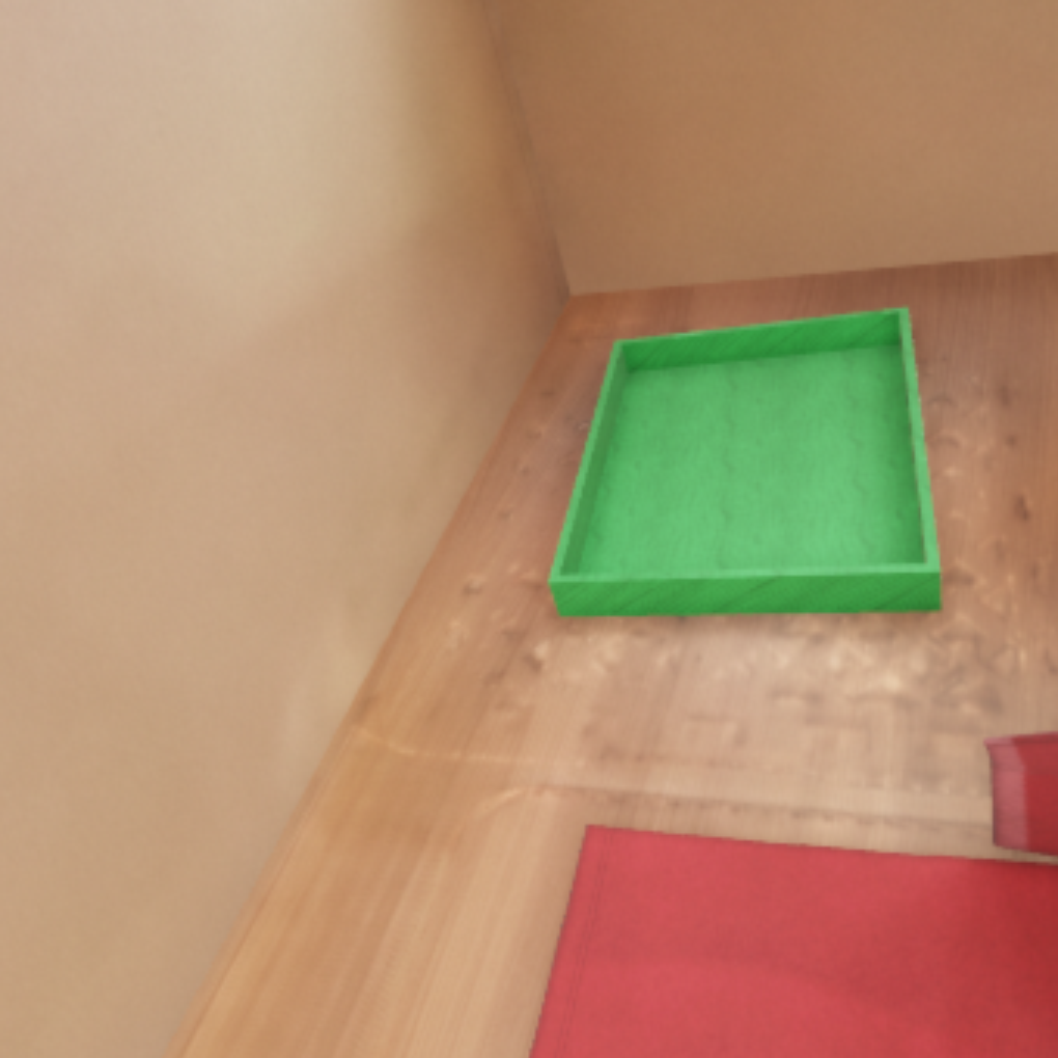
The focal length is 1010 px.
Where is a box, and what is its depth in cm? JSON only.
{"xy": [807, 409], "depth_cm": 91.7}
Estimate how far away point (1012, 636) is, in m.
0.673
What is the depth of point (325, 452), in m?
0.762
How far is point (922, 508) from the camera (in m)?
0.732
